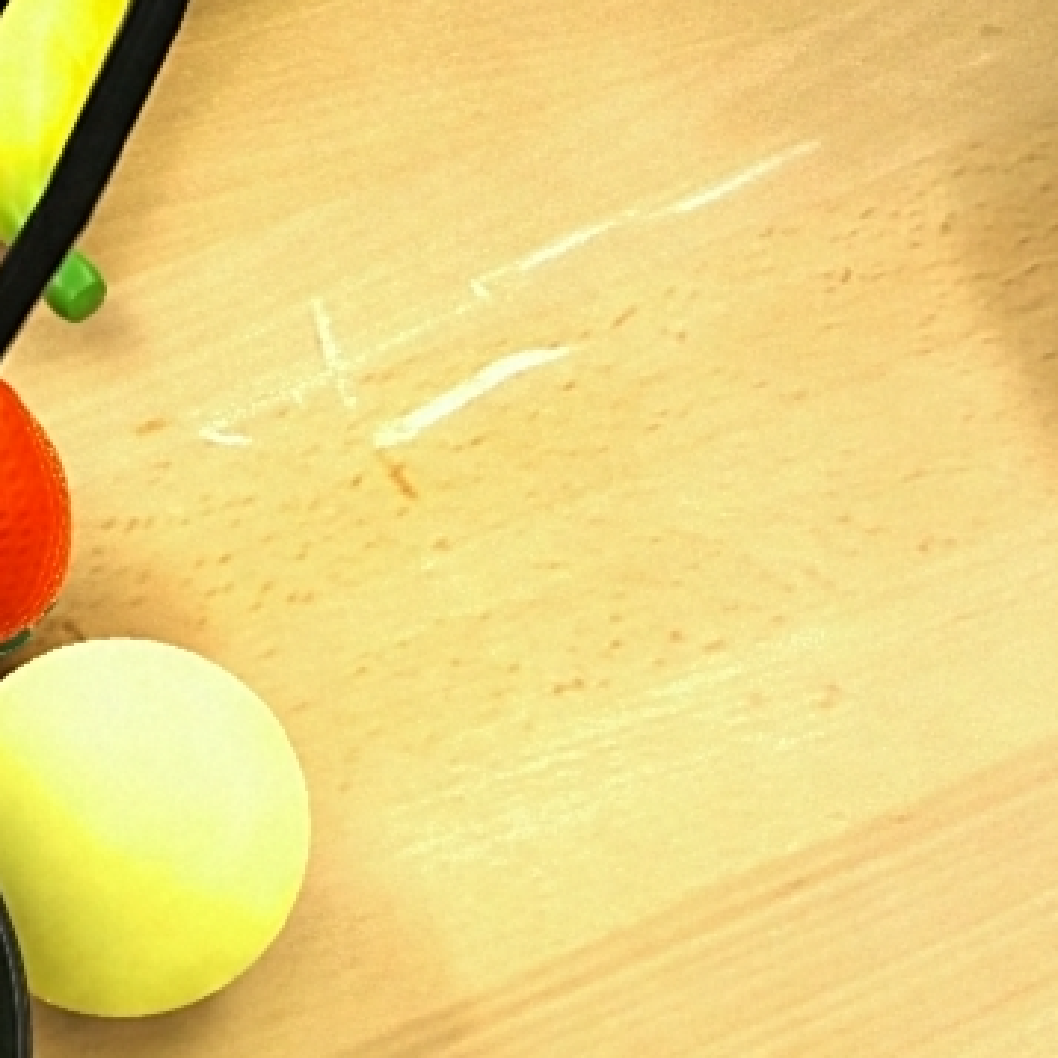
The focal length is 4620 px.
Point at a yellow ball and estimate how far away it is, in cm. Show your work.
Location: (179, 766)
Opposite edges: (59, 649), (214, 989)
Span in the image = √((214 - 59)² + (989 - 649)²) = 374 px
Physical span ≈ 5.8 cm
Distance from the camera = focal length · physical span / span in the image = 4620 · 5.8 / 374 = 71.6 cm
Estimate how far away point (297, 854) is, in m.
0.715
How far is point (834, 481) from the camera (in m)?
0.818
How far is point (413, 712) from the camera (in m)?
0.779
